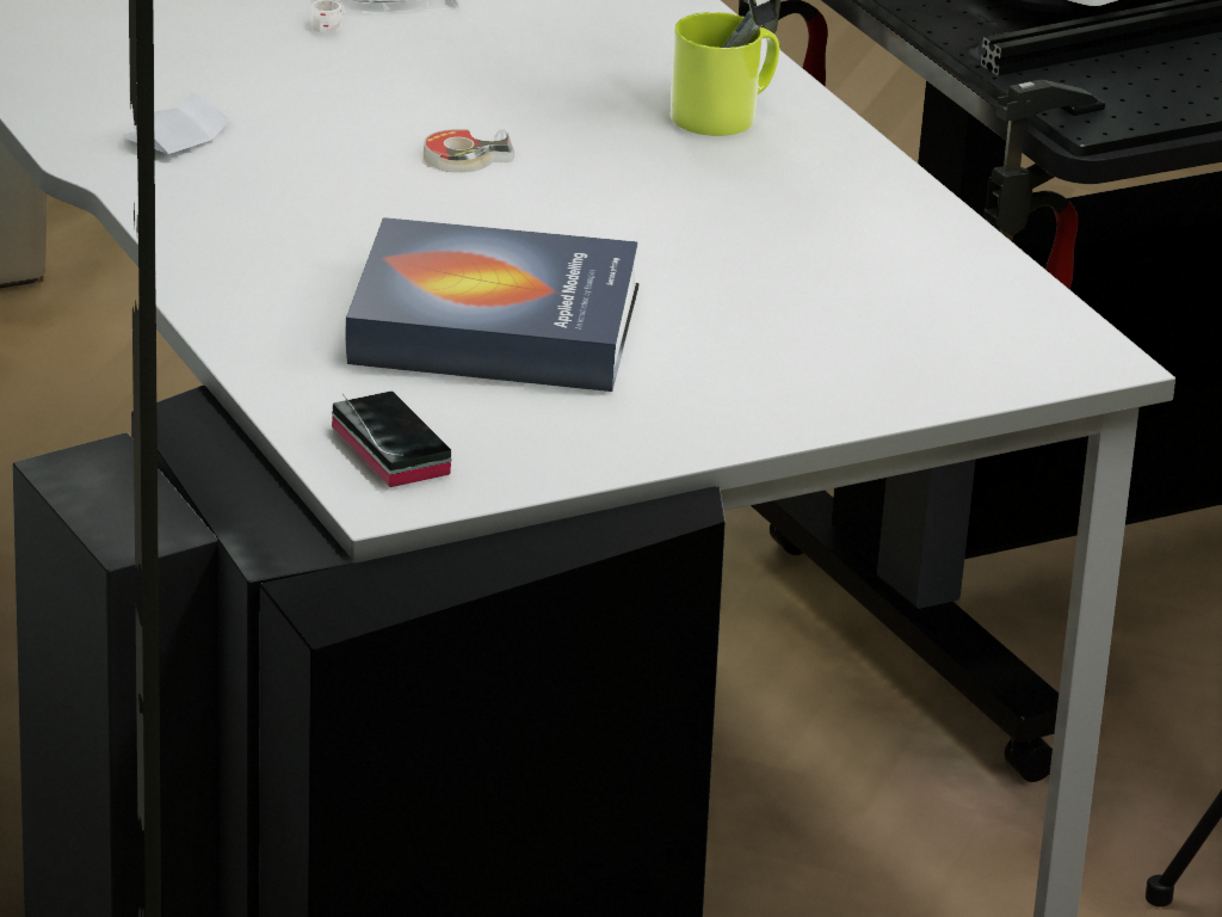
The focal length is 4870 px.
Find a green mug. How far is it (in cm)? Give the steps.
Position in the image: (704, 84)
Opposite edges: (721, 135), (728, 13)
Size in pixels = sqrt((728 - 721)^2 + (135 - 13)^2) = 122 px
Real size ≈ 12.4 cm
Depth = focal length * real size / size in pixels = 4870 * 12.4 / 122 = 495.0 cm
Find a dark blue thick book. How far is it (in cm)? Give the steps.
Position in the image: (525, 295)
Opposite edges: (356, 289), (631, 317)
Size in pixels = sqrt((631 - 356)^2 + (317 - 289)^2) = 276 px
Real size ≈ 24.5 cm
Depth = focal length * real size / size in pixels = 4870 * 24.5 / 276 = 432.3 cm
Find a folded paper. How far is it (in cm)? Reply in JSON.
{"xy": [198, 128], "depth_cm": 464.8}
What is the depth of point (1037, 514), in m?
5.32
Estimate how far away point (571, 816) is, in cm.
413.5
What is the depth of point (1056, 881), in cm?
460.3
